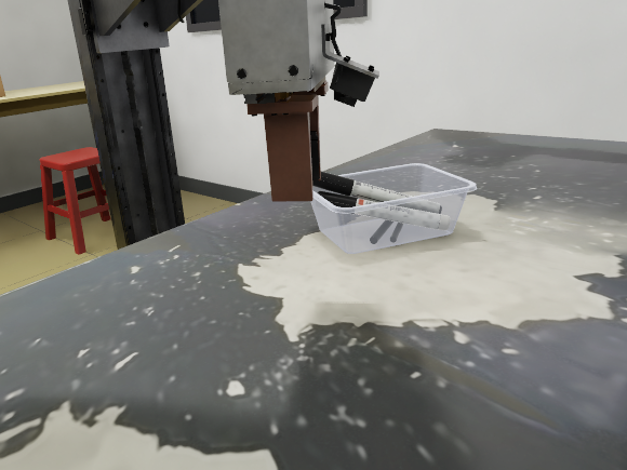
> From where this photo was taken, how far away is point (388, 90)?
223.1cm
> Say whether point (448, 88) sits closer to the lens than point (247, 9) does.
no
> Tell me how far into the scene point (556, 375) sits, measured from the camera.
34.3cm
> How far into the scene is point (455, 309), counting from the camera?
42.3cm
